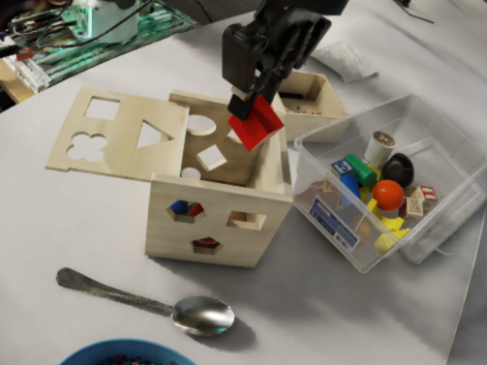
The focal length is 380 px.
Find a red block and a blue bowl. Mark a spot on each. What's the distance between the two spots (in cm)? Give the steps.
Red block: at (262, 119), depth ~ 34.7 cm
Blue bowl: at (122, 346), depth ~ 30.6 cm
Offset across the image ~ 24.5 cm
Depth offset = 34.7 - 30.6 = 4.1 cm
Straight-line distance = sqrt(offset across the image**2 + depth offset**2) = sqrt(24.5**2 + 4.1**2) = 24.8 cm
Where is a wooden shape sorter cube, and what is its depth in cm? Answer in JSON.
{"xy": [244, 174], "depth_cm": 52.7}
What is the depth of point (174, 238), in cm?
40.4
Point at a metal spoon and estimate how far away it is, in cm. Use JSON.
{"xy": [195, 313], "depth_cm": 40.8}
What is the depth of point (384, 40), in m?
1.146
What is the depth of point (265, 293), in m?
0.462
